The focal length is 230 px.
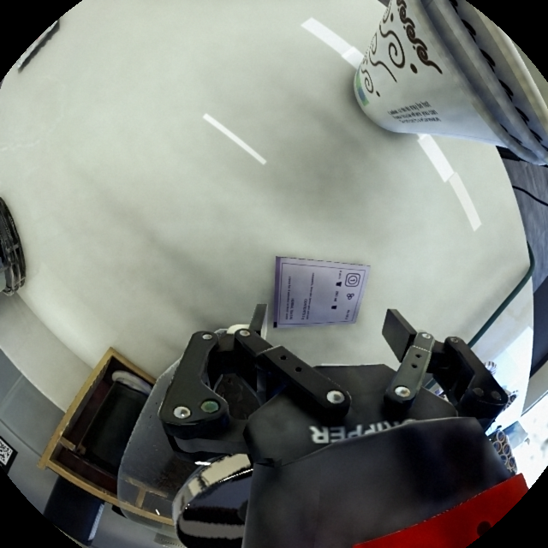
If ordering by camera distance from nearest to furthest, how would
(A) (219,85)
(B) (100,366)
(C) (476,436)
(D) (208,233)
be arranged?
(C) (476,436) → (A) (219,85) → (D) (208,233) → (B) (100,366)

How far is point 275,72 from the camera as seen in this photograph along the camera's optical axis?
0.113m

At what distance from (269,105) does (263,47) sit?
48mm

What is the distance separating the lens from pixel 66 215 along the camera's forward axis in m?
0.167

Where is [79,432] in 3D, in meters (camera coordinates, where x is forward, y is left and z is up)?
(0.199, 0.297, -0.242)

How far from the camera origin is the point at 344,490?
0.084 feet

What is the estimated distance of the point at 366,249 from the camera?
6.69 inches

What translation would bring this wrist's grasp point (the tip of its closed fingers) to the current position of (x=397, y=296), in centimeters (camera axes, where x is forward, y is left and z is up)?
(2.1, -7.4, 0.9)

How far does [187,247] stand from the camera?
17.9cm

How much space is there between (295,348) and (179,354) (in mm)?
136

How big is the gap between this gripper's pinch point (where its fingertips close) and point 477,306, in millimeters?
194

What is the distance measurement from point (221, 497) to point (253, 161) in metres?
0.206

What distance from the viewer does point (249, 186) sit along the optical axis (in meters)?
0.153

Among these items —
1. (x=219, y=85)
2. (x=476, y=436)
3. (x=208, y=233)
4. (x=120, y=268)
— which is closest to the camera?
(x=476, y=436)

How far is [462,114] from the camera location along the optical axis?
0.042 m

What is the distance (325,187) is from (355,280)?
7.8 cm

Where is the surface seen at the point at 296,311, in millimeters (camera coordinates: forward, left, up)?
(195, -19, -32)

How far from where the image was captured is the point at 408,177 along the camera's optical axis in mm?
140

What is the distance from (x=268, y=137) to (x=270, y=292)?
4.79 inches

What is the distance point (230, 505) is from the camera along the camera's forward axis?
79 mm

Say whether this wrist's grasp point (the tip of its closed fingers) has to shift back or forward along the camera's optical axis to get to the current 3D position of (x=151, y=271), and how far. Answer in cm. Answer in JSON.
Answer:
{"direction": "forward", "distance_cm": 2.4}

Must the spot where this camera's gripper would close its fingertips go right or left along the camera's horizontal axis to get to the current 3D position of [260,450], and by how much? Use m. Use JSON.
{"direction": "left", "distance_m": 0.042}

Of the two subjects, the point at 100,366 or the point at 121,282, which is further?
the point at 100,366

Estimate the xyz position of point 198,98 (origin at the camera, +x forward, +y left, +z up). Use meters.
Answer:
(0.123, 0.053, 0.124)

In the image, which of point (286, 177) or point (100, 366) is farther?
point (100, 366)

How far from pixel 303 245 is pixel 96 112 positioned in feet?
0.715

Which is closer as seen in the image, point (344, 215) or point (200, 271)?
point (344, 215)
